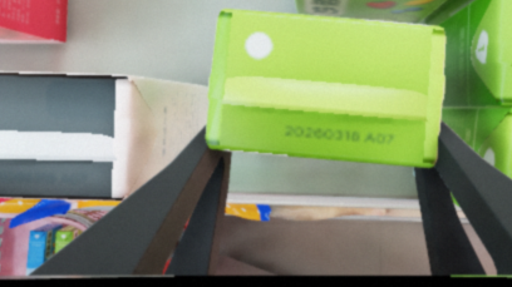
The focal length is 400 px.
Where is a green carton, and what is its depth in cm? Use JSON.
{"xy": [324, 92], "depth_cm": 10.8}
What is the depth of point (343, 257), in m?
1.471
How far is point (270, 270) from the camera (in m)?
1.470
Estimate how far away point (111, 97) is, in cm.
12.4
